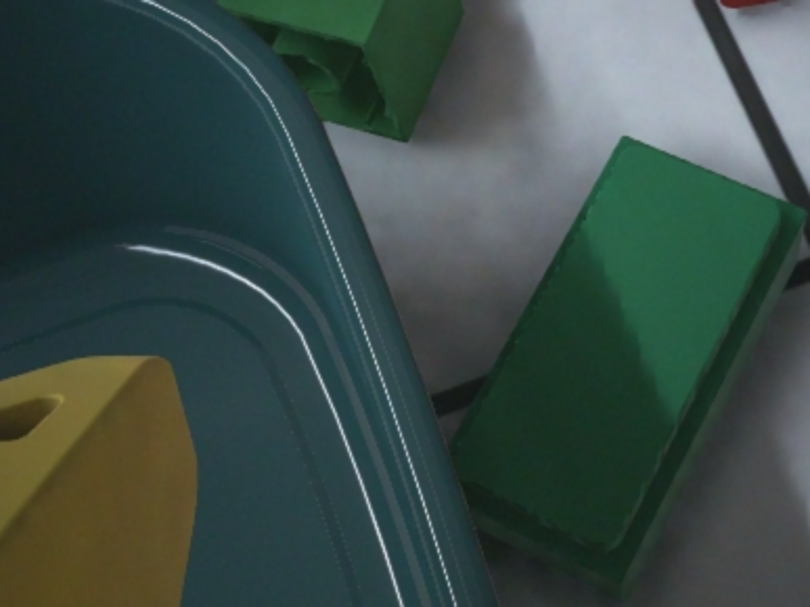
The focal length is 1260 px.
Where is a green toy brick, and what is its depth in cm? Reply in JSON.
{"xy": [605, 444], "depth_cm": 17.7}
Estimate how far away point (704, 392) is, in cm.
18.3
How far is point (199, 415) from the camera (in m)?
0.21
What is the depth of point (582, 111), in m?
0.22
